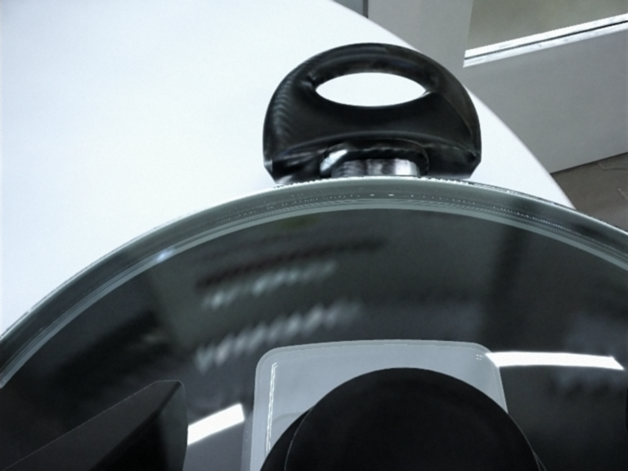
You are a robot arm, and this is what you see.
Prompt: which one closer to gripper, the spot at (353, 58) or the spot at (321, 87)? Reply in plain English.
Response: Measured against the spot at (353, 58) and the spot at (321, 87), the gripper tips sit closer to the spot at (353, 58).

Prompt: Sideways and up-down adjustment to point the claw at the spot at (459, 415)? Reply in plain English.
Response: The planar move that aligns the end effector with the spot at (459, 415) is 11 mm to the right and 7 mm down.

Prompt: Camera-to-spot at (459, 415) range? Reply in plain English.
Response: The range from the camera to the spot at (459, 415) is 119 mm.

